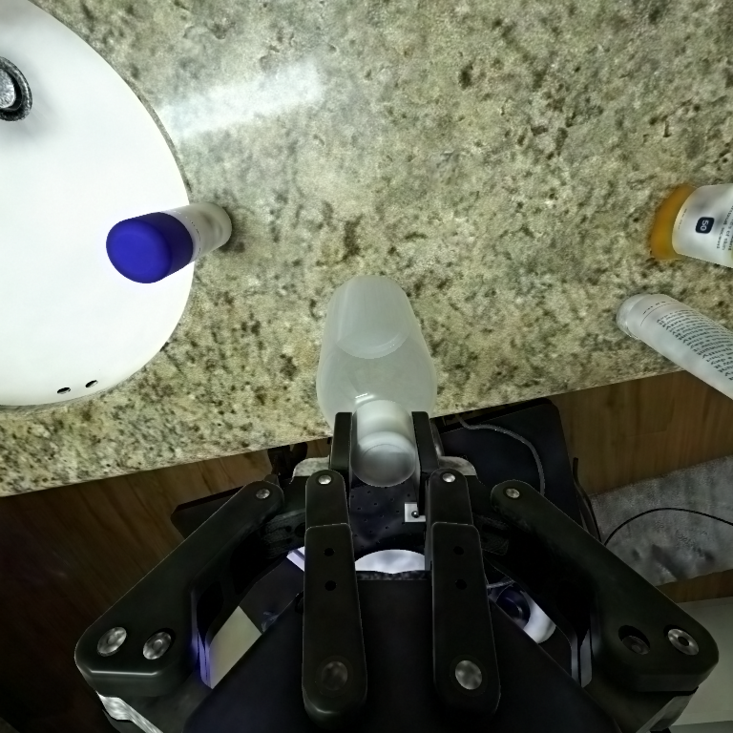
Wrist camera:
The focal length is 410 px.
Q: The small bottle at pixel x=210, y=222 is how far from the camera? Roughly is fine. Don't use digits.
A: Twenty-nine centimetres
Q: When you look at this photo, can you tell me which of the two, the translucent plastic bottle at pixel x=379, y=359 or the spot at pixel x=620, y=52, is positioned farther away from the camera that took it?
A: The spot at pixel x=620, y=52
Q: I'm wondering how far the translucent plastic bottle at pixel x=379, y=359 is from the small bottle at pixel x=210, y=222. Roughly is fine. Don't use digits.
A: Nineteen centimetres
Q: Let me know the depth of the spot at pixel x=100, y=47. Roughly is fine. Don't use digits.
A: Twenty-eight centimetres
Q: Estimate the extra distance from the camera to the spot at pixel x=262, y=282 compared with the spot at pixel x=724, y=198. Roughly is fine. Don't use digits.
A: Nine centimetres
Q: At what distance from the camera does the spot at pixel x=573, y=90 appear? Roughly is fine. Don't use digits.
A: Twenty-nine centimetres
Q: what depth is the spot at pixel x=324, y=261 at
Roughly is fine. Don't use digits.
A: Thirty-five centimetres
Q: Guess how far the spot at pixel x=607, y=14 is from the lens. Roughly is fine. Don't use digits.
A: Twenty-seven centimetres
